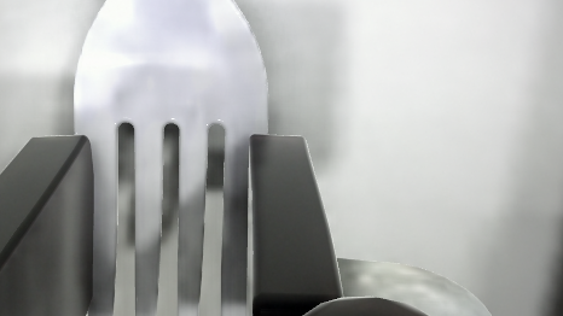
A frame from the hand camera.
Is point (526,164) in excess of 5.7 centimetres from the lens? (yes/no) yes
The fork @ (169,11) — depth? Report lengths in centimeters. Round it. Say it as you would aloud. eight centimetres
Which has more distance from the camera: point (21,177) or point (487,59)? point (487,59)
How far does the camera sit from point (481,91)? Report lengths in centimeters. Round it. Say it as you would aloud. ten centimetres
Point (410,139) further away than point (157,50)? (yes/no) yes
